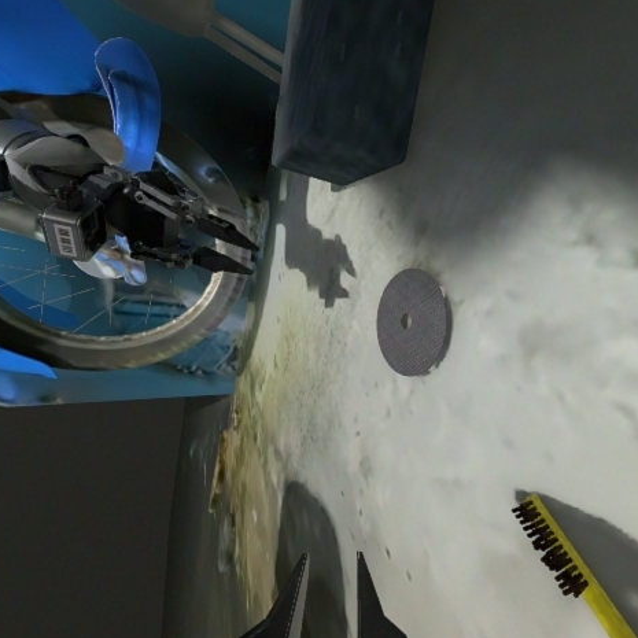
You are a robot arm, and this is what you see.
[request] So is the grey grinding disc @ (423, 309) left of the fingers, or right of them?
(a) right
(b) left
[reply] (a)
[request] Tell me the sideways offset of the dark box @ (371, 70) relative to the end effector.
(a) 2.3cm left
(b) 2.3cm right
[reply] (b)
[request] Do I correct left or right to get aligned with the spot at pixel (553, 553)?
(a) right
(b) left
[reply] (a)
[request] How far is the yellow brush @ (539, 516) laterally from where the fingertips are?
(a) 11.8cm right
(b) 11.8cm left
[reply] (a)
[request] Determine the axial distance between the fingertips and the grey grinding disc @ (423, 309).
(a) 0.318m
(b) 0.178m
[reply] (b)
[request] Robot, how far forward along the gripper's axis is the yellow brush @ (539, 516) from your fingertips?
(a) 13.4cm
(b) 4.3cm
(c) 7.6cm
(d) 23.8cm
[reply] (c)
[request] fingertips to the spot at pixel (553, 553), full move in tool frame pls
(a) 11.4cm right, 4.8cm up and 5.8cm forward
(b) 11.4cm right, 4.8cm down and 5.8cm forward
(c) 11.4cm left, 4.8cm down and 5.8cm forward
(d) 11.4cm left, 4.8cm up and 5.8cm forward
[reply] (b)
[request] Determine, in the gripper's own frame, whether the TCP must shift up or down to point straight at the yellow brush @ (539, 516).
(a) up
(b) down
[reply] (b)
